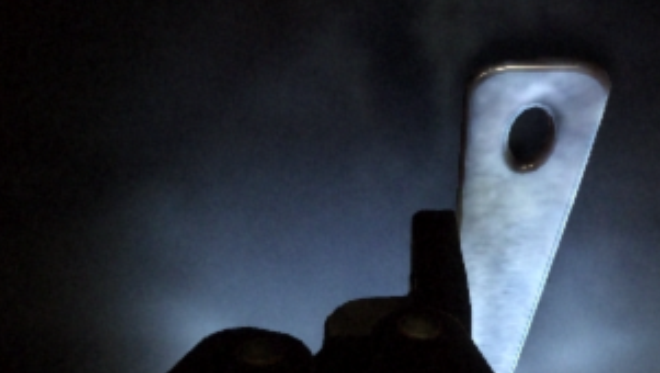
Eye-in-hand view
spatial distance the spot at pixel <380, 273> to the spot at pixel <588, 205> (cm) = 4.1
camera depth of the spot at pixel <47, 209> (cm) = 18.2
the spot at pixel <380, 181> camera range (cm) = 17.2
depth at the spot at pixel <191, 130> (cm) = 16.4
the spot at pixel <476, 110> vs the spot at pixel <380, 273> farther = spot at pixel <380, 273>
